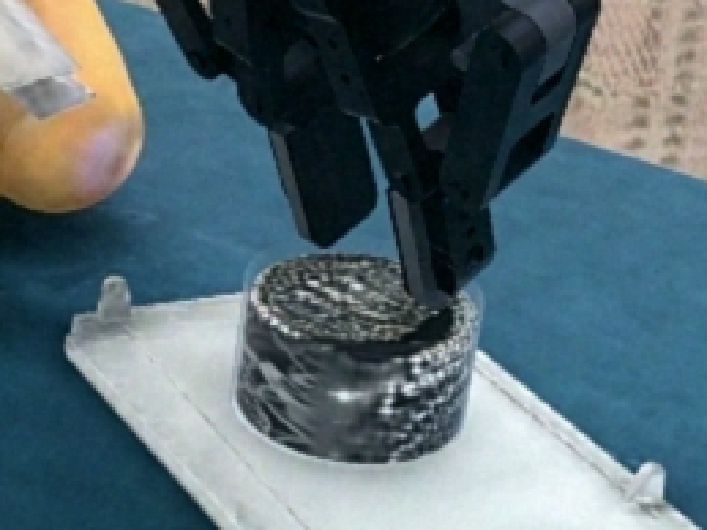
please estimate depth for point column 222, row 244 Approximately 22.6 inches.
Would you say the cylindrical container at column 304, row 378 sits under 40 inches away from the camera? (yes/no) Yes.
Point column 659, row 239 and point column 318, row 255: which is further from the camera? Point column 659, row 239.
